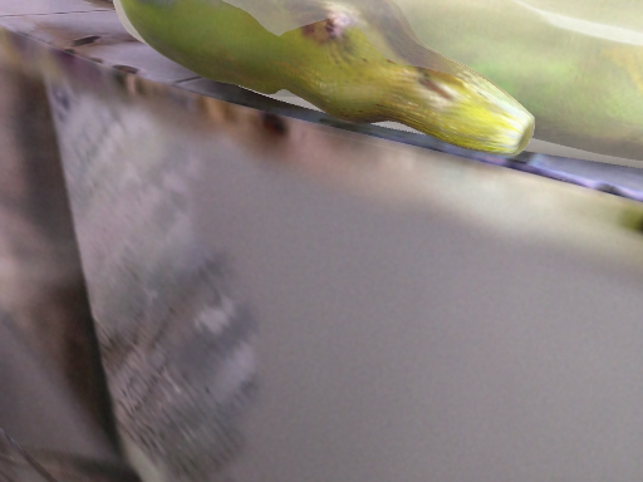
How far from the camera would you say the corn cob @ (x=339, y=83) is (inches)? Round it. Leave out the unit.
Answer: 6
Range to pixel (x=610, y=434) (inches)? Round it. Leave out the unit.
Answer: 7
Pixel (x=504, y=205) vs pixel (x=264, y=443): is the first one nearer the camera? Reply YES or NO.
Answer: YES
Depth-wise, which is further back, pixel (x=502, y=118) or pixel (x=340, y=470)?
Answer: pixel (x=340, y=470)
